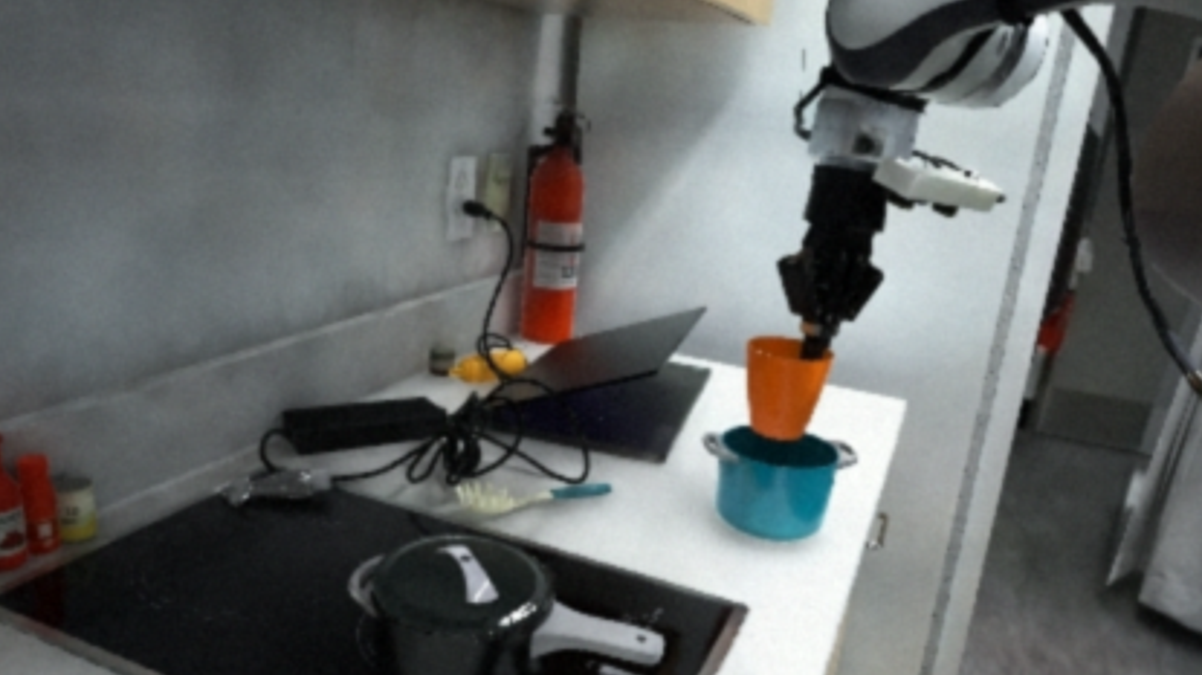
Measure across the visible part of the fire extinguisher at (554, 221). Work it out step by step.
Real size ~ 8.8 cm
Edge pixels: (524, 220), (581, 223)
Apparent size = sqrt((581 - 524)**2 + (223 - 220)**2) = 57 px
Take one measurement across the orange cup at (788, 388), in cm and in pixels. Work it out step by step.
Real size ~ 6.8 cm
Edge pixels: (747, 388), (825, 388)
Apparent size = 825 - 747 = 78 px
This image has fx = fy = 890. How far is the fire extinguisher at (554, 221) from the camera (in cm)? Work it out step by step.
Depth = focal length * real size / apparent size = 890 * 8.8 / 57 = 137.4 cm
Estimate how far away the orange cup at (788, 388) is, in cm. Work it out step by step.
Depth = focal length * real size / apparent size = 890 * 6.8 / 78 = 77.6 cm
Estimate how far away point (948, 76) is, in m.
0.645
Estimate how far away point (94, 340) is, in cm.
75.9
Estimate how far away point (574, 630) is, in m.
0.538
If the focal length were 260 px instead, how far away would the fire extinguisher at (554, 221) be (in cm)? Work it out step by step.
Depth = focal length * real size / apparent size = 260 * 8.8 / 57 = 40.1 cm
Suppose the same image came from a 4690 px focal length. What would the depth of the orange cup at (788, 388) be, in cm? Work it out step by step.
Depth = focal length * real size / apparent size = 4690 * 6.8 / 78 = 408.9 cm
